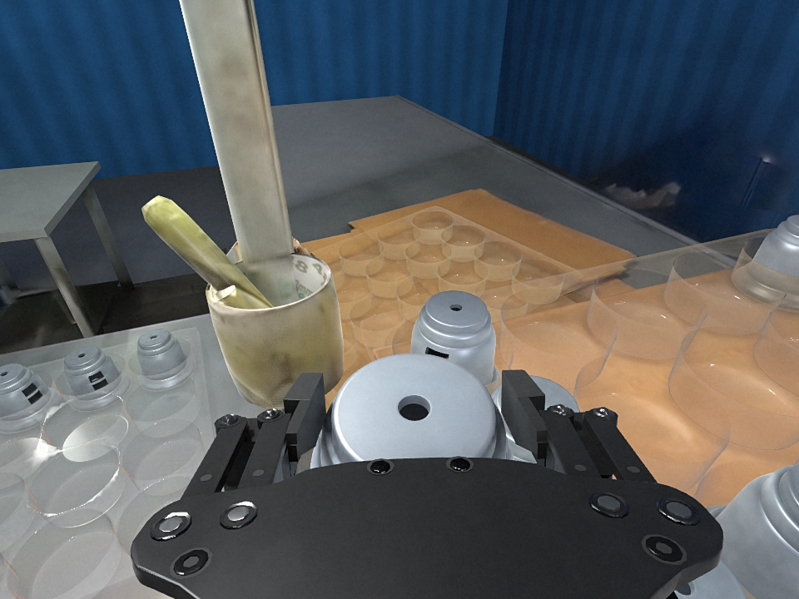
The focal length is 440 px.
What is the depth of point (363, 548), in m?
0.064
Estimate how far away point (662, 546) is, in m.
0.062
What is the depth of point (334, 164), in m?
1.691
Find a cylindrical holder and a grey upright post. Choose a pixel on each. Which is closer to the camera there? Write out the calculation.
Cylindrical holder: pixel (250, 347), depth ≈ 30.3 cm
Grey upright post: pixel (230, 24), depth ≈ 26.0 cm
Compare the depths: 26.0 < 30.3
Answer: grey upright post
